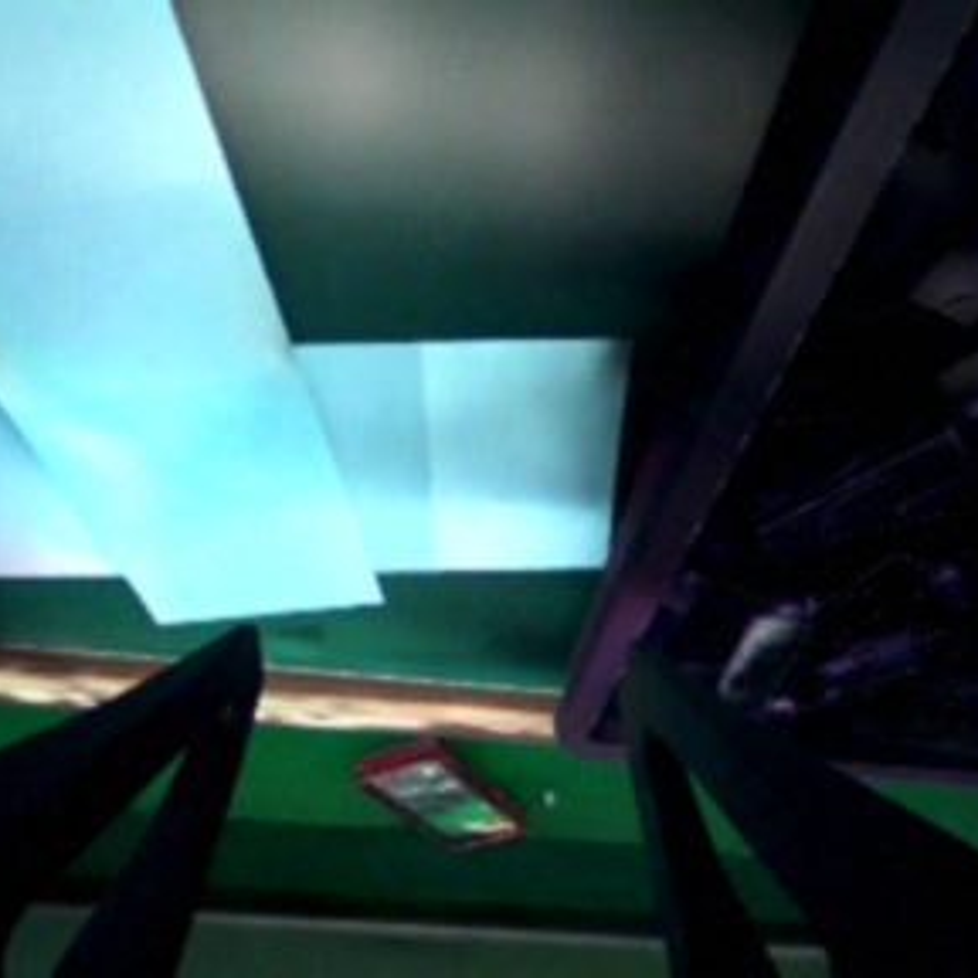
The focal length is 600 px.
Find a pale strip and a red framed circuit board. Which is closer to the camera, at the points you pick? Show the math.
Pale strip: pixel (521, 415), depth: about 17.5 cm
Red framed circuit board: pixel (470, 799), depth: about 33.7 cm
Depths: 17.5 < 33.7
Closer: pale strip
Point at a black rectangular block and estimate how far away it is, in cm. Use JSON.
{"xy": [769, 643], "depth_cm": 17.3}
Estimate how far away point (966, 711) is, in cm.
20.4
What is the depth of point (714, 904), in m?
0.087
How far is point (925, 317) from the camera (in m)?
0.120
